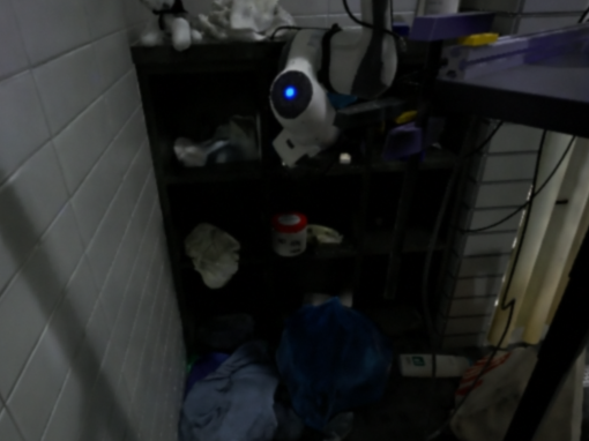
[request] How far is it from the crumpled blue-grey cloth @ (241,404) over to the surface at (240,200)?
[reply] about 574 mm
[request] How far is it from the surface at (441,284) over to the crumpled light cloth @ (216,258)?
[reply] about 672 mm
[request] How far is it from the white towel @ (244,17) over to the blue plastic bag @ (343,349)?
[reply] about 811 mm
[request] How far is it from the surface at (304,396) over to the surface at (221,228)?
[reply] about 537 mm
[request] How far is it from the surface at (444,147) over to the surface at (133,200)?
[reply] about 822 mm
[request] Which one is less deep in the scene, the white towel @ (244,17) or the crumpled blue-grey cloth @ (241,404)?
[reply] the white towel
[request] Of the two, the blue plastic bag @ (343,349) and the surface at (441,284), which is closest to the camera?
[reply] the blue plastic bag @ (343,349)
